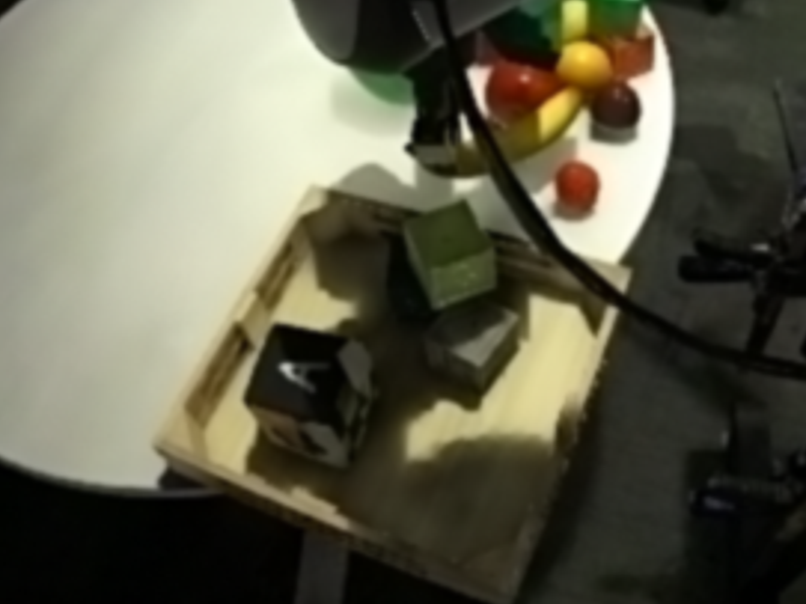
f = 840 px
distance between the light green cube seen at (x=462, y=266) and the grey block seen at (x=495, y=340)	63 millimeters
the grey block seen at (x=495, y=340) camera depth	635 millimeters
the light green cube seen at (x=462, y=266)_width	62 millimeters
